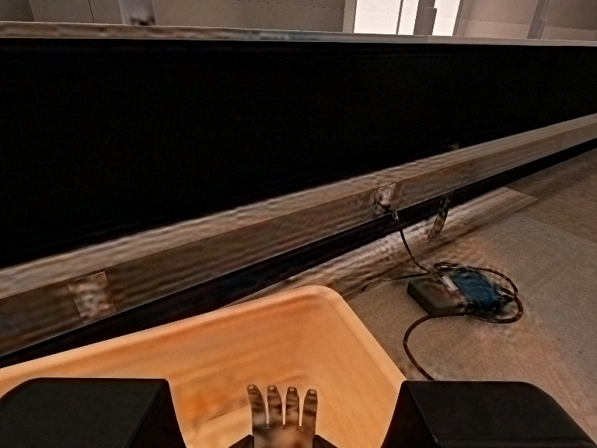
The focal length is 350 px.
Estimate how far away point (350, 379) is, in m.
0.323
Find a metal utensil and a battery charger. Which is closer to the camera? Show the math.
Metal utensil: pixel (300, 435), depth ≈ 13.4 cm
Battery charger: pixel (462, 299), depth ≈ 113.7 cm
Depths: 13.4 < 113.7
Closer: metal utensil
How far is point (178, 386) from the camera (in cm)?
32.7
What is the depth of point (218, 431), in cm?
35.0
